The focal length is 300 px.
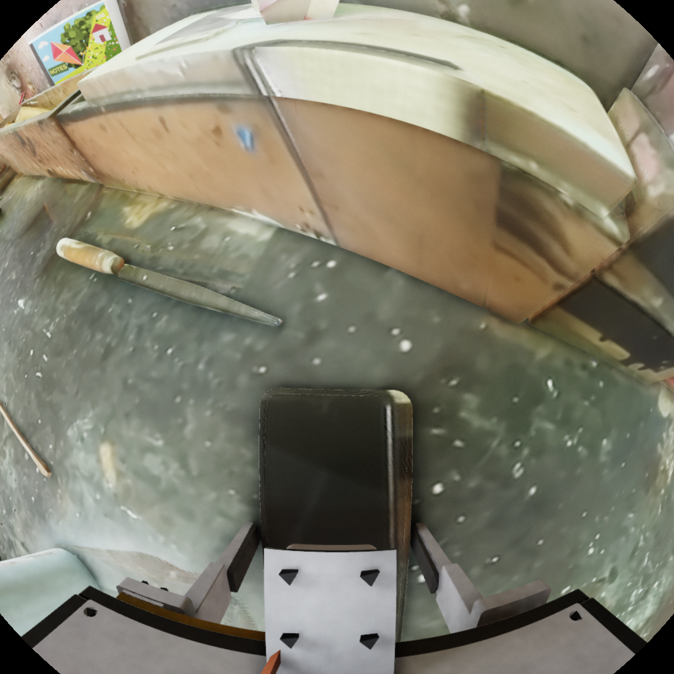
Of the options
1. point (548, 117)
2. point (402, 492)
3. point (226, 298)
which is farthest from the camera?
point (226, 298)

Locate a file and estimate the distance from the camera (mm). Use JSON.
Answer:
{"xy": [194, 293], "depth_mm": 174}

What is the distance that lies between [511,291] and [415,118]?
109 millimetres

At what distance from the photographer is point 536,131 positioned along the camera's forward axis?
6.6cm

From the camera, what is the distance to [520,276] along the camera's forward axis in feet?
0.441

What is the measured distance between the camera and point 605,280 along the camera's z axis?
0.345 ft

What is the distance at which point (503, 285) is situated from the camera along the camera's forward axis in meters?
0.148

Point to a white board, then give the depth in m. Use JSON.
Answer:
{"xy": [411, 72], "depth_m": 0.068}

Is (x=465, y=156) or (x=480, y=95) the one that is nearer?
(x=480, y=95)

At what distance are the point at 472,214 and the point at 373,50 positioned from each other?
0.264 ft

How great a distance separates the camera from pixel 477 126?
0.076 meters

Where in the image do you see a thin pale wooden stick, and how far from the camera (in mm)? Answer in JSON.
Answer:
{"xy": [43, 468], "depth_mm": 132}

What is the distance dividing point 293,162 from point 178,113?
7.5 cm

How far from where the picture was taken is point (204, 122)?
120mm

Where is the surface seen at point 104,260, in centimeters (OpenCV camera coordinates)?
(-17.2, -5.7, 17.1)

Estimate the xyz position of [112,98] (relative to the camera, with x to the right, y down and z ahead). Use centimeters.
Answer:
(-14.0, -14.9, 10.7)

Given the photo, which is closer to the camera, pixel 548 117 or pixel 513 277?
pixel 548 117

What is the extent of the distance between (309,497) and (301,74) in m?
0.186

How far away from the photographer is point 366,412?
0.149 m

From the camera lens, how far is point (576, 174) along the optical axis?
2.76 inches
